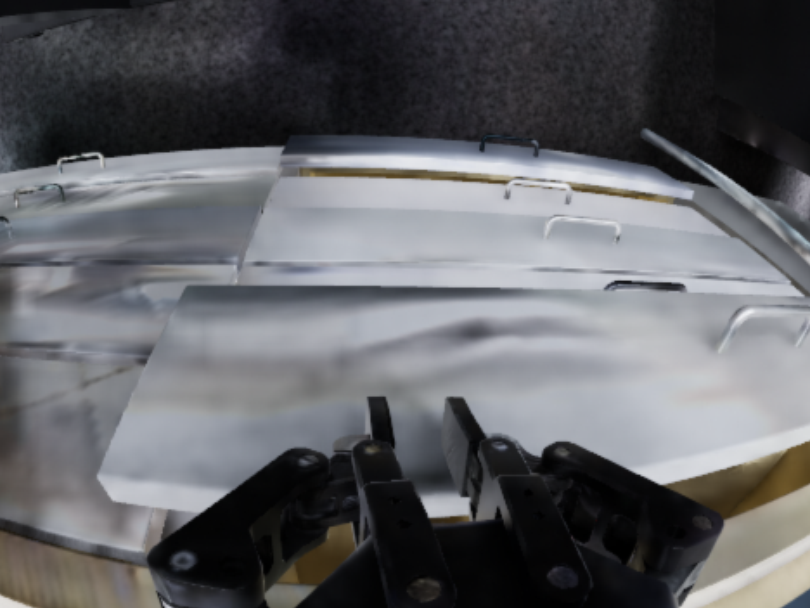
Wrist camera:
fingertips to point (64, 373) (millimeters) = 270
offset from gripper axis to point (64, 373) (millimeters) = left by 239, then down by 33
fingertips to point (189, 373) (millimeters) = 105
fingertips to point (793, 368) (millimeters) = 276
